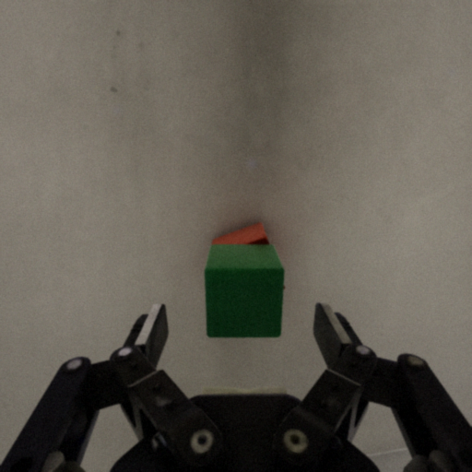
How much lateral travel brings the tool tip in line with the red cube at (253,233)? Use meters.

0.012 meters to the right

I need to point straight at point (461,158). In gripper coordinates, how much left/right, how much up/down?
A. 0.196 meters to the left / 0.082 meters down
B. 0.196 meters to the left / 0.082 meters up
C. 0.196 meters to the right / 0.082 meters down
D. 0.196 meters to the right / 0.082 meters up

D. 0.196 meters to the right / 0.082 meters up

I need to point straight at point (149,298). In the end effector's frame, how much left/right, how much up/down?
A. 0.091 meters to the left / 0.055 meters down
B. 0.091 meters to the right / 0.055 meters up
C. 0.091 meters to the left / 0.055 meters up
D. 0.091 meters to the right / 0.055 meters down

A. 0.091 meters to the left / 0.055 meters down

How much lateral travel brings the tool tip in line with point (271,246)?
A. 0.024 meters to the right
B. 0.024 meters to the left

A. 0.024 meters to the right

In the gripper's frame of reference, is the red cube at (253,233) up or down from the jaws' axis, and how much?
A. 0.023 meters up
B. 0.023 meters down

A. 0.023 meters up

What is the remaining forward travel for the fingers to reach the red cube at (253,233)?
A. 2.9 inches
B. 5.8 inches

A. 2.9 inches

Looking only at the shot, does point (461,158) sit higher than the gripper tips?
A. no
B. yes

B. yes

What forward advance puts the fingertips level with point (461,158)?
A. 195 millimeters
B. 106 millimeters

B. 106 millimeters

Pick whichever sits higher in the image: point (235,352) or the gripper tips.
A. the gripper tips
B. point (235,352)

A. the gripper tips

